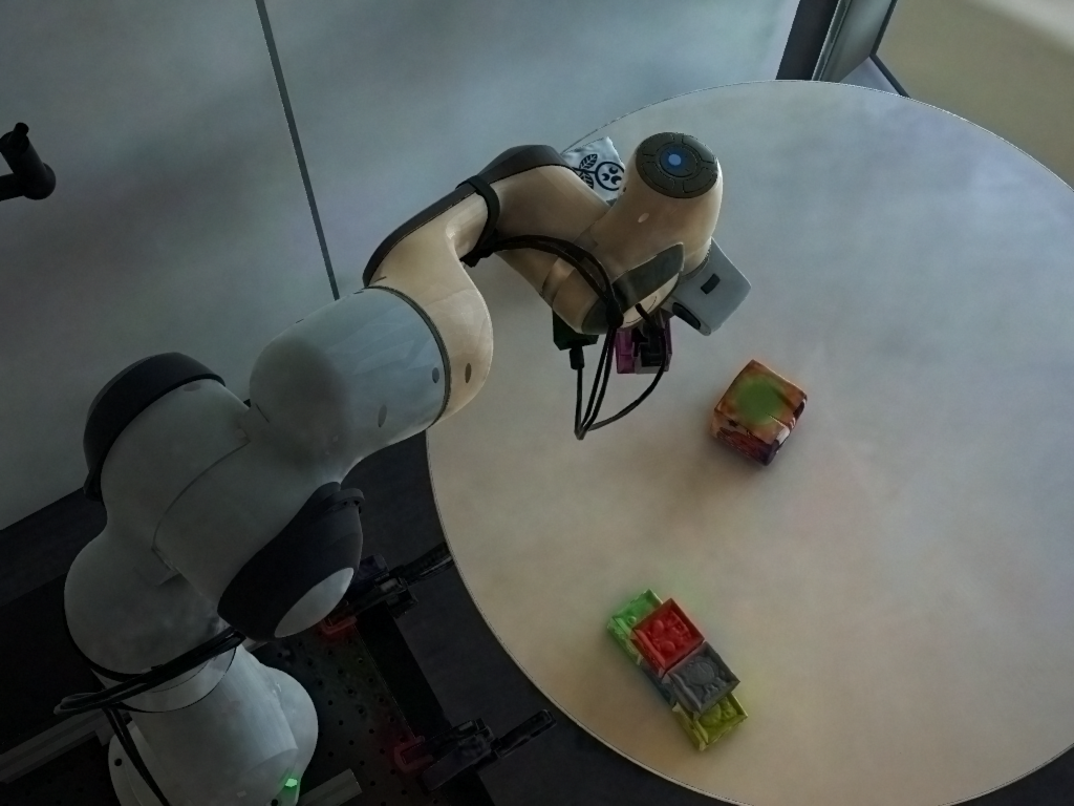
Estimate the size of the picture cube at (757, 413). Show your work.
Physical span ≈ 10.1 cm
Edge pixels: (734, 449), (781, 376)
Span in the image = √((781 − 734)² + (449 − 376)²) = 87 px
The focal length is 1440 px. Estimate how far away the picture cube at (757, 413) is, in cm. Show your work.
Depth = focal length × physical span ÷ span in the image = 1440 × 10.1 ÷ 87 = 167.2 cm
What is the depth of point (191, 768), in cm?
118.1
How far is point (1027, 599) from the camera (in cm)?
161.1
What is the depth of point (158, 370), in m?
0.969
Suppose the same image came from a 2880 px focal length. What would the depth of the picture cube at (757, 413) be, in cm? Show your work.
Depth = focal length × physical span ÷ span in the image = 2880 × 10.1 ÷ 87 = 334.3 cm
